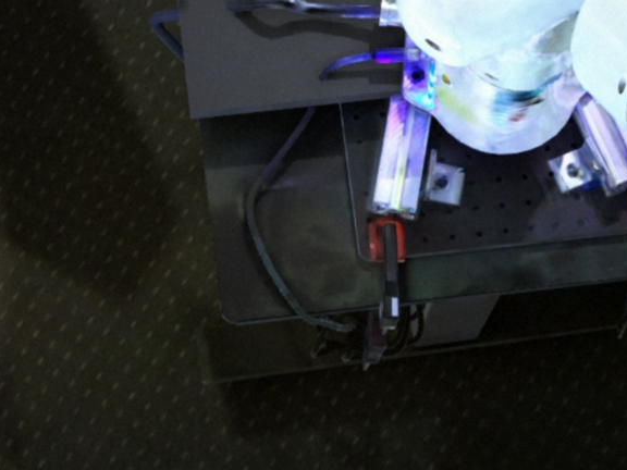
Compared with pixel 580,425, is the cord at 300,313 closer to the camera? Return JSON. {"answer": true}
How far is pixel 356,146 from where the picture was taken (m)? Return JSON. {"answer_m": 2.02}
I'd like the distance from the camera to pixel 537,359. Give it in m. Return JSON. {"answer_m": 2.73}
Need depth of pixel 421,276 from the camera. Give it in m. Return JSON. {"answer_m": 2.01}
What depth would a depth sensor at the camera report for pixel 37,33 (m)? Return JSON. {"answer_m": 2.83}
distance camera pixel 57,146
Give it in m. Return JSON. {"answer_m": 2.79}
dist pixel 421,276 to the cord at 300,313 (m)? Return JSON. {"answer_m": 0.12}
